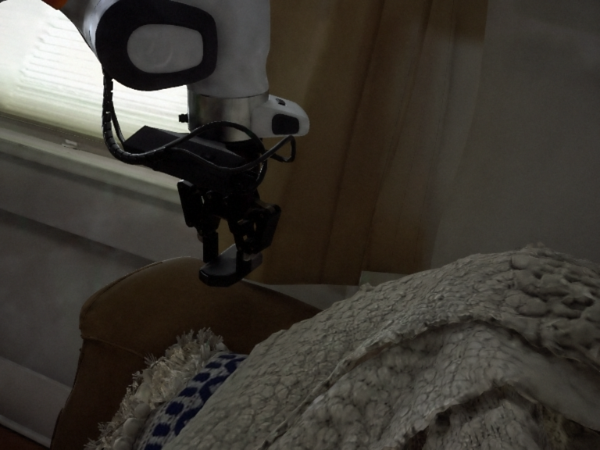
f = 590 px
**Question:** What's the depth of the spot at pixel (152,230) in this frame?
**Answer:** Depth: 1.13 metres.

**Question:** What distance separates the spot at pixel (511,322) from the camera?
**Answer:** 0.39 metres, roughly.

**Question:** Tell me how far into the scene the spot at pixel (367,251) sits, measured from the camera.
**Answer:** 0.88 metres or so.

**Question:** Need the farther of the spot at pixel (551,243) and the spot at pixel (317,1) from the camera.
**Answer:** Probably the spot at pixel (551,243).

